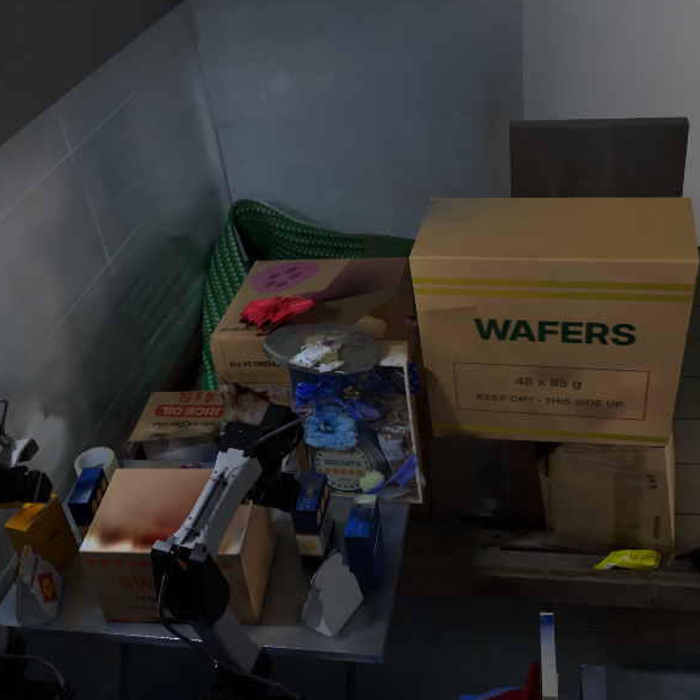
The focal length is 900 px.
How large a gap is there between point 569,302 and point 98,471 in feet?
3.483

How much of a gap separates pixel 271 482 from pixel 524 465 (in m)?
0.771

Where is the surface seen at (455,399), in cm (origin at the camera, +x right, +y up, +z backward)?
(21.9, -10.3, -185.4)

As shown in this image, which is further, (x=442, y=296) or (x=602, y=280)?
(x=442, y=296)

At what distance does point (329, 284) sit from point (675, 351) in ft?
2.706

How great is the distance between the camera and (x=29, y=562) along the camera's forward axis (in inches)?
71.29

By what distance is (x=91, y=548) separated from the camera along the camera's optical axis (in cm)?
170.2

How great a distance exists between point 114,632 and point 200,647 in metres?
0.439

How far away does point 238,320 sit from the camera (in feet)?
6.682

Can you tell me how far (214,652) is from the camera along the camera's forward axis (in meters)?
1.450

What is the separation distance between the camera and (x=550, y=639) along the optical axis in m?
1.472

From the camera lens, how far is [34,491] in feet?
5.467

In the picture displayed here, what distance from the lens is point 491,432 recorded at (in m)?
1.896

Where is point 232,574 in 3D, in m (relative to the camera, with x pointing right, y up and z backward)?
(-0.221, -0.421, -1.681)

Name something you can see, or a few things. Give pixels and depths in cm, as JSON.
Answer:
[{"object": "cream slab", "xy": [546, 654], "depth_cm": 145.7}, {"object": "blue carton", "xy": [370, 531], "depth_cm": 173.0}, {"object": "white scalloped box", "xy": [331, 597], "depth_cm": 170.0}, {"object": "grey disc", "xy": [360, 358], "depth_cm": 181.1}, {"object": "large brown carton", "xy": [500, 322], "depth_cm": 168.5}]

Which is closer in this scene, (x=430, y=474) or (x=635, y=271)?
(x=635, y=271)

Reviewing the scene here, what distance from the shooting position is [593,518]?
2031mm
